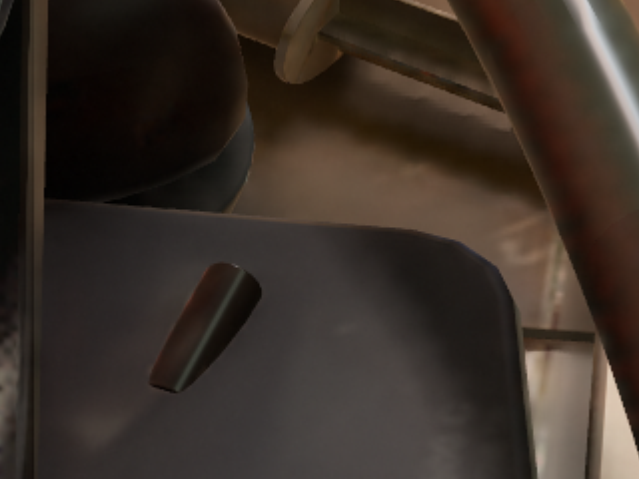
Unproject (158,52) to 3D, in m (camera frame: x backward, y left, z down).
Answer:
(-0.409, 0.019, -0.022)

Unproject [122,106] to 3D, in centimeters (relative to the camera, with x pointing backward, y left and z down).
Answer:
(-40.8, 2.4, -1.6)

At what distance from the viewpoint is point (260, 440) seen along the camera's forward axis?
37.4 cm

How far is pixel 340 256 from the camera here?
399 millimetres

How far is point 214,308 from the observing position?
38.7 cm

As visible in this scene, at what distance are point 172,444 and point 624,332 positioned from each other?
5.4 cm

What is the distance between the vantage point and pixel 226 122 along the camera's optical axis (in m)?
0.421

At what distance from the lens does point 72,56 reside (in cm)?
40.4

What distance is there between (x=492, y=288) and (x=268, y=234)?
0.028 metres

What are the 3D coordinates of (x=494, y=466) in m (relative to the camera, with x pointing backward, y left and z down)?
(-0.371, -0.019, 0.025)

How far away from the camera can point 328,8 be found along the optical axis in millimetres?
455

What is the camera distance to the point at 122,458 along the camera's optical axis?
372 mm

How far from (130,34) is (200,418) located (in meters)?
0.054

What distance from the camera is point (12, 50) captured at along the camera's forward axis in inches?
13.38

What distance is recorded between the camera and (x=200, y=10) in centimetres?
41.3

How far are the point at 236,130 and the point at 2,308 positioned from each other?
0.093 metres
